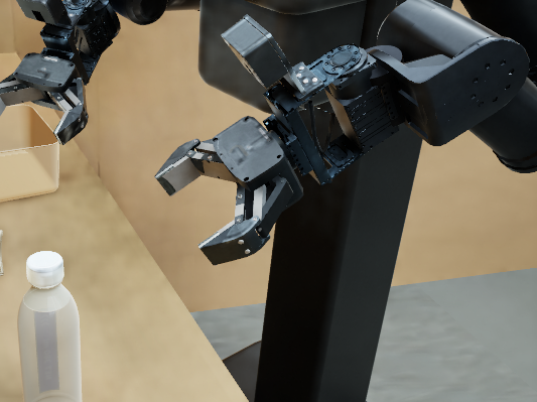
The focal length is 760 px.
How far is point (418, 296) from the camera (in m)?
2.41
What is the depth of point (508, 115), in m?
0.73
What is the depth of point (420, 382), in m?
2.07
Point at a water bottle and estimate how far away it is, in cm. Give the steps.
Position in the image: (60, 371)
Endpoints: (18, 343), (80, 340)
Apparent size = sqrt((80 - 18)**2 + (343 - 340)**2) = 62 px
Actual size ~ 5.6 cm
Depth = focal length * actual size / apparent size = 760 * 5.6 / 62 = 68.6 cm
